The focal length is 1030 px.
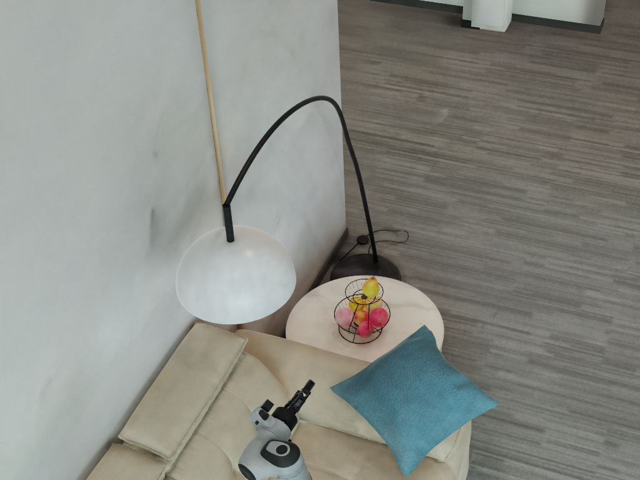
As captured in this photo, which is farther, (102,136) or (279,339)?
(279,339)

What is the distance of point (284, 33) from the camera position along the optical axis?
158.57 inches

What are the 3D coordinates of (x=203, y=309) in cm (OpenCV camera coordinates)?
(-35.3, 20.9, 312.8)

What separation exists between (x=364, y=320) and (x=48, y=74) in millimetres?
2051

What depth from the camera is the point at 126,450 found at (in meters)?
3.332

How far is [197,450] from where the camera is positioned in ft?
11.396

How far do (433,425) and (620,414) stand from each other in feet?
3.749

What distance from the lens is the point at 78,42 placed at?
2.748m

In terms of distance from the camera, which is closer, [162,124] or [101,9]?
[101,9]

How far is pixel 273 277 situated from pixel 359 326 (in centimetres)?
120.3

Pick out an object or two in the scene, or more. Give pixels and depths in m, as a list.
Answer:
- blue cushion (419, 380): 3.659 m
- floor lamp (257, 272): 3.118 m
- fruit basket (364, 297): 4.243 m

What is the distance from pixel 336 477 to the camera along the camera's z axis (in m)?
3.690

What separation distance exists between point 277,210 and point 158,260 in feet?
3.274

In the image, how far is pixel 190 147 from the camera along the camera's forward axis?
11.435ft

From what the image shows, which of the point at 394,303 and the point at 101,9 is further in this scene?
the point at 394,303

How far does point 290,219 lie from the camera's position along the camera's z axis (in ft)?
14.868

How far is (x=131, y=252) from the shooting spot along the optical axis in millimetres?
3262

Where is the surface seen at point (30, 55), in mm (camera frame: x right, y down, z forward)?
(-720, -459, 2568)
